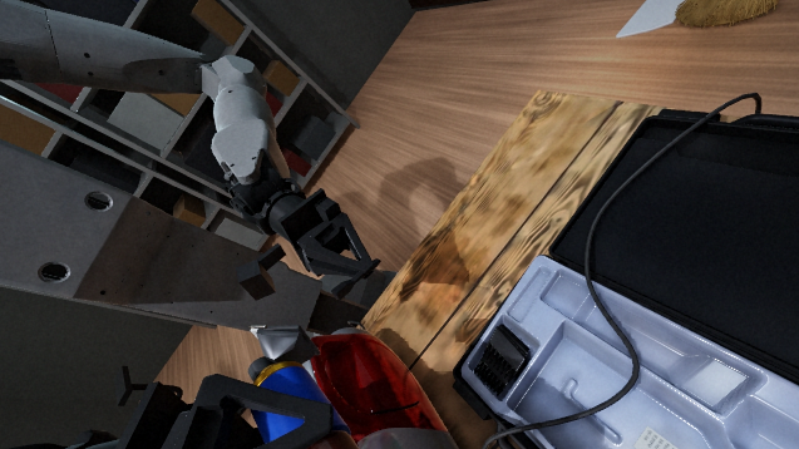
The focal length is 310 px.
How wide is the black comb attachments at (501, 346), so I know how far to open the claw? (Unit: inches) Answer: 2.0 inches
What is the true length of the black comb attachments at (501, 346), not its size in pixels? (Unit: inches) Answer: 2.9 inches
